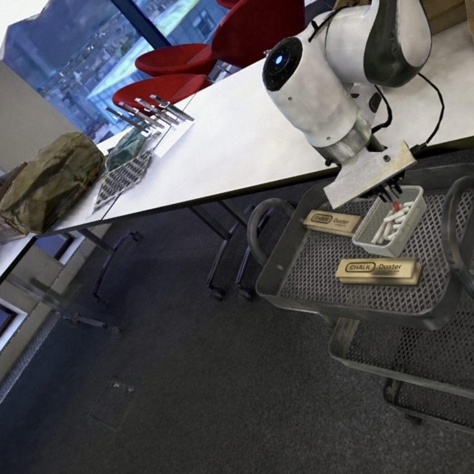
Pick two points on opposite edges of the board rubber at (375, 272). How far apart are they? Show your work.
Real size ≈ 15.3 cm
Opposite edges: (336, 272), (422, 272)
Size in pixels = 422 − 336 = 86 px
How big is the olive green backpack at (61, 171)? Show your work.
Real size ≈ 49.9 cm
Opposite edges: (15, 225), (91, 138)
Size in pixels = √((91 − 15)² + (225 − 138)²) = 116 px
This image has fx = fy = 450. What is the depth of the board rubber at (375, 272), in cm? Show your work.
Distance from the camera = focal length × real size ÷ size in pixels = 450 × 15.3 ÷ 86 = 80.1 cm
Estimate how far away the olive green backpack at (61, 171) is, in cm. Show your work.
Distance from the camera = focal length × real size ÷ size in pixels = 450 × 49.9 ÷ 116 = 193.6 cm
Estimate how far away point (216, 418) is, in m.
1.738
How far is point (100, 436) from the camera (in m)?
2.130
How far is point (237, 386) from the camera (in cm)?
177.6
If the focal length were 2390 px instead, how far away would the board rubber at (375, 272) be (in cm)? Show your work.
Distance from the camera = focal length × real size ÷ size in pixels = 2390 × 15.3 ÷ 86 = 425.2 cm
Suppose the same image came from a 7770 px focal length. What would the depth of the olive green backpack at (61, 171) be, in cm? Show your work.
Distance from the camera = focal length × real size ÷ size in pixels = 7770 × 49.9 ÷ 116 = 3342.4 cm
